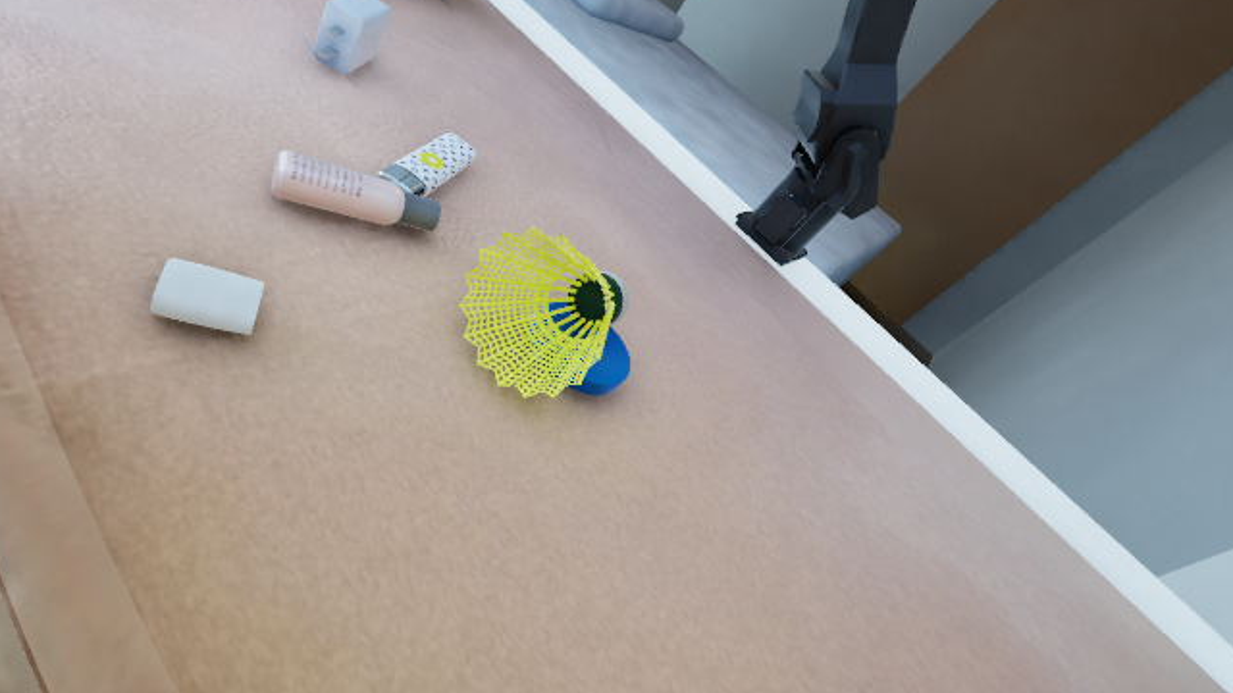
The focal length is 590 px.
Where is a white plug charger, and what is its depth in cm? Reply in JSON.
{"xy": [340, 37], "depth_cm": 35.3}
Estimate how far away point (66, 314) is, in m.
0.178
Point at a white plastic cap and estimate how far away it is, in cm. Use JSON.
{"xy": [176, 283], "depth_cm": 18.8}
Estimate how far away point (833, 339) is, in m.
0.485
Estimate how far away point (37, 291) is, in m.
0.178
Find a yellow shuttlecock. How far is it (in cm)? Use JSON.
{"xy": [598, 305], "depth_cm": 27.6}
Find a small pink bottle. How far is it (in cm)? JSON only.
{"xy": [338, 181], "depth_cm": 25.8}
